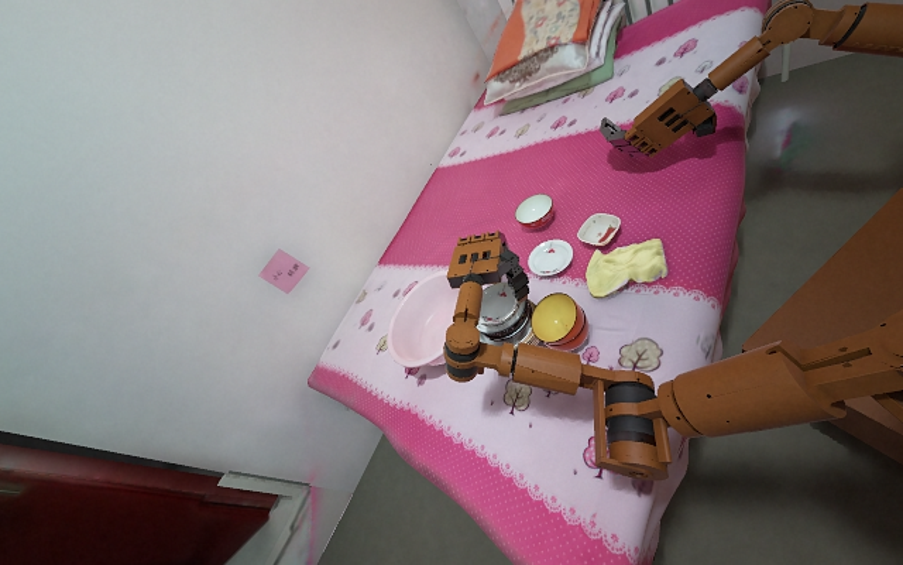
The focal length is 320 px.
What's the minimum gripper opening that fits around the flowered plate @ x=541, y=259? 5.2 inches.
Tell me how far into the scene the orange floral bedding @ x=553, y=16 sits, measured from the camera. 52.9 inches.
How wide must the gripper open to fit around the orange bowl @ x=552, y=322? 5.2 inches.
